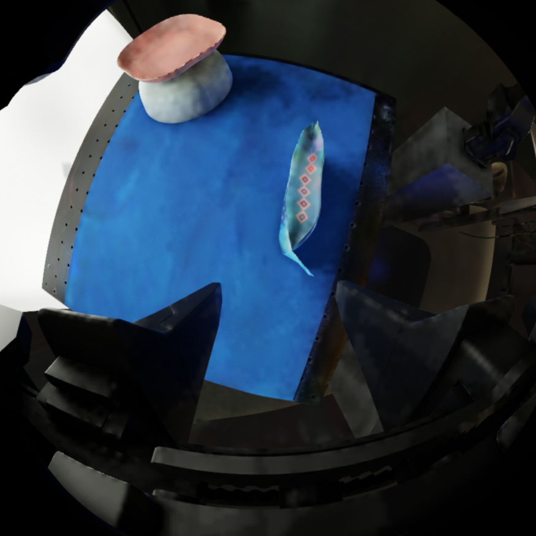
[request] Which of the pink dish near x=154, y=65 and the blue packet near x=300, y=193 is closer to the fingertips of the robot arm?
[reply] Should be the blue packet.
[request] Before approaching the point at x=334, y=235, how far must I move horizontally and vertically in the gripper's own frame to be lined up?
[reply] The alignment correction needed for the point at x=334, y=235 in the end effector's frame is 80 millimetres to the right and 15 millimetres down.
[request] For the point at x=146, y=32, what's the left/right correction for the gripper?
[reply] About 173 millimetres to the left.
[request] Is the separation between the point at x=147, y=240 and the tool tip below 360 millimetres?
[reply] Yes
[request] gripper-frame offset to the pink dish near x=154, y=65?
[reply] It's 149 millimetres to the left, 219 millimetres up and 177 millimetres forward.
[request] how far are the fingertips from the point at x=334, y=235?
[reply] It measures 186 millimetres.
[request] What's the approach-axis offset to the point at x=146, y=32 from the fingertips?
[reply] That'd be 182 millimetres.
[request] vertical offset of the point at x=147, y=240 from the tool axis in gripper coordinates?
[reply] For the arm to point straight at the point at x=147, y=240, its up/down shift in the end effector's frame is 18 millimetres down.
